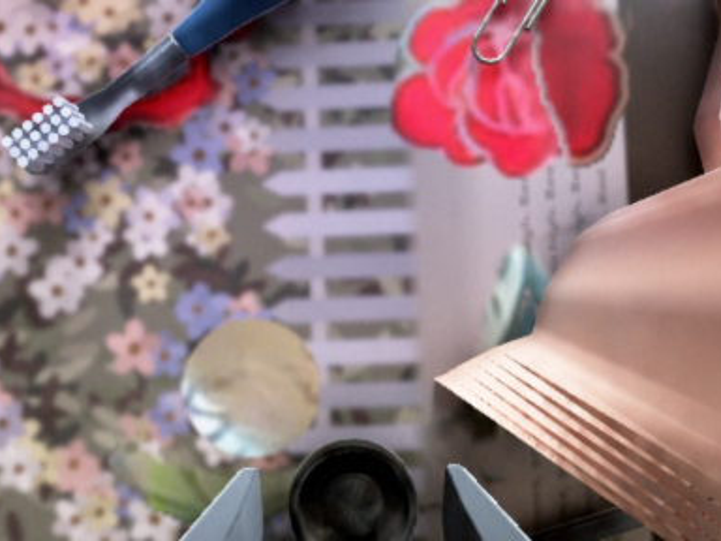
[request] How big a vertical shift, in the gripper's own frame, aims the gripper at point <104, 119>? Give it in cm.
[reply] up by 6.3
[request] Is point <507, 365> or point <706, 168> nearer my end effector?
[reply] point <507, 365>
[request] Would moving the gripper 8 centimetres in its pointing direction leave it still before point <104, 119>? Write 1 for yes and 0 for no.
[reply] 0
[request] If you want to line up with point <104, 119>, is it a left or a right move?
[reply] left
